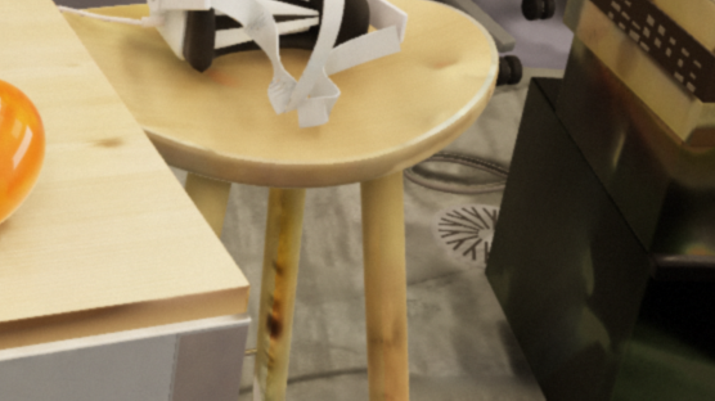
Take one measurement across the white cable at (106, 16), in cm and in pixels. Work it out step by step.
Physical size ≈ 8.4 cm
Endpoints: (69, 13), (164, 22)
Apparent size = √((164 − 69)² + (22 − 13)²) = 95 px
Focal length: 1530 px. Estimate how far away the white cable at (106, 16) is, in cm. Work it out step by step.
Depth = focal length × physical size / apparent size = 1530 × 8.4 / 95 = 135.3 cm
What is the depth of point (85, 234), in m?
0.846
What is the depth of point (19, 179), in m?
0.810
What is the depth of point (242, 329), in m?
0.828
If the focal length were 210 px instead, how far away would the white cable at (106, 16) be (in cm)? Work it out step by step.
Depth = focal length × physical size / apparent size = 210 × 8.4 / 95 = 18.6 cm
